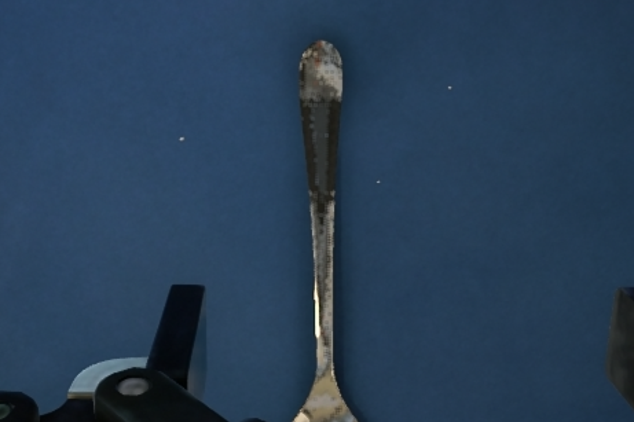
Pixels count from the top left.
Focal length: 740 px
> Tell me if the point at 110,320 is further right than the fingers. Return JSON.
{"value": false}
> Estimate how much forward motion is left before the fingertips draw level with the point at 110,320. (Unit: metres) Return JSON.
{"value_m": 0.070}
